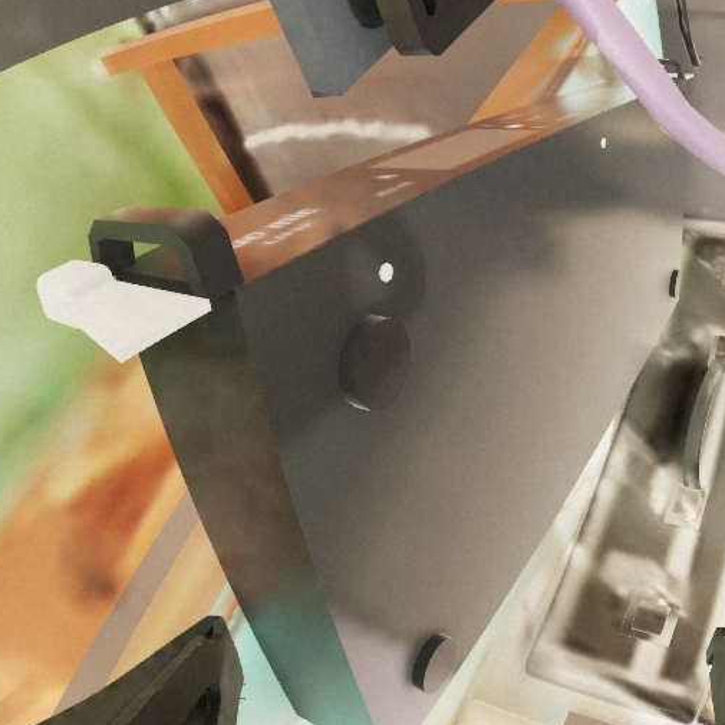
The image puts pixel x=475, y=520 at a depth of 8.6 inches.
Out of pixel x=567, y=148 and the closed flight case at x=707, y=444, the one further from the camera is the closed flight case at x=707, y=444.
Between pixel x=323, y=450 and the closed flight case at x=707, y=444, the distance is 18.4 inches.
